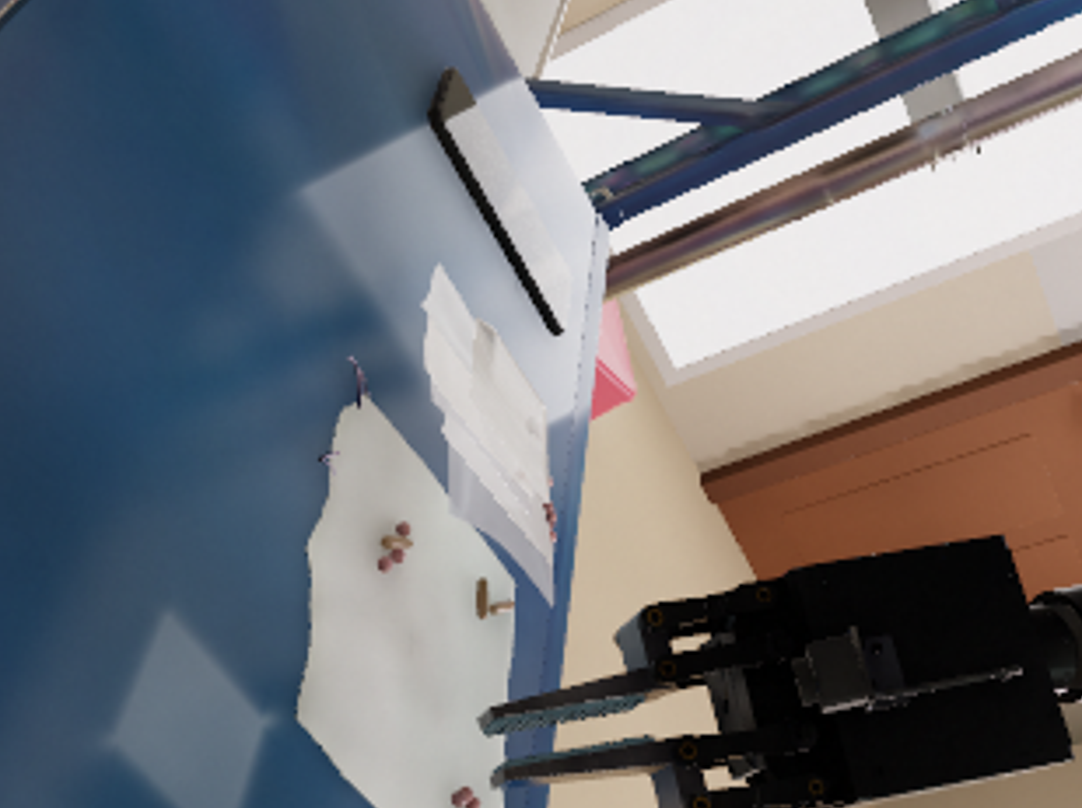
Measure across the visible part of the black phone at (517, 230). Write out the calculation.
Physical span ≈ 15.3 cm
Endpoints: (438, 86), (566, 318)
Apparent span = √((566 - 438)² + (318 - 86)²) = 265 px
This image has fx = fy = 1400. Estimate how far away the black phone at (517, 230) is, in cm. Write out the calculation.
Depth = focal length · physical span / apparent span = 1400 · 15.3 / 265 = 80.8 cm
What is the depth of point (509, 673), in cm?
63.4
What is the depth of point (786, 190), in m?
1.078
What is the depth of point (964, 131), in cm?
101.9
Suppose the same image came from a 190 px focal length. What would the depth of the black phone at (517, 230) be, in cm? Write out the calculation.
Depth = focal length · physical span / apparent span = 190 · 15.3 / 265 = 11.0 cm
